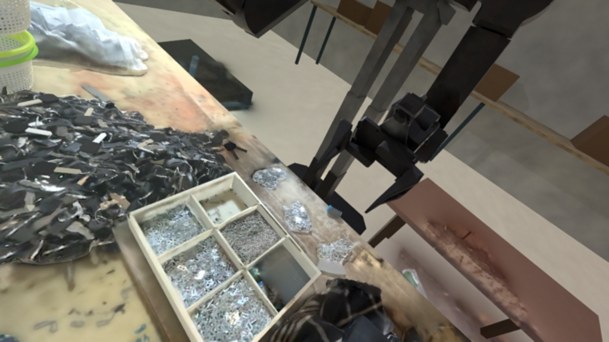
- What's the z-distance of point <489, 52> from the camera? Measure in centimetres.
- about 49 cm
- farther from camera: point <129, 225> than point <468, 49>? Reply YES or NO.
- NO
- Which sits closer to the camera, point <409, 114> or point <152, 218>, in this frame?
- point <409, 114>
- Would point <225, 297> be more than 20 cm from the camera in this shot? Reply YES or NO.
- YES
